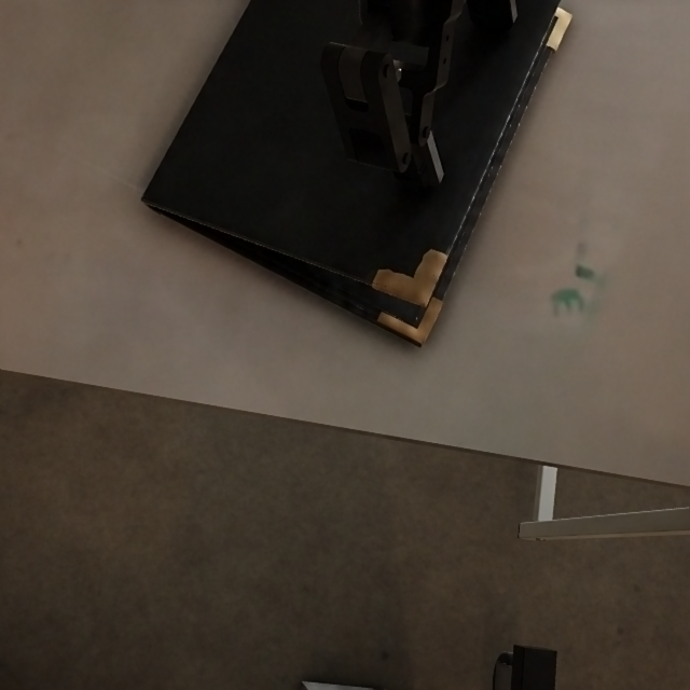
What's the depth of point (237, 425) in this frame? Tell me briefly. It's about 120.2 centimeters away.
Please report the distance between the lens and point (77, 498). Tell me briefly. Roughly 115.3 centimeters from the viewpoint.
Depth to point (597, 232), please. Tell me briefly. I'd say 51.8 centimeters.
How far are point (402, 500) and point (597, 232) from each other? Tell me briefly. Estimated: 74.6 centimeters.
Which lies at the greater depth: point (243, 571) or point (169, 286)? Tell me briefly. Point (243, 571), I'd say.
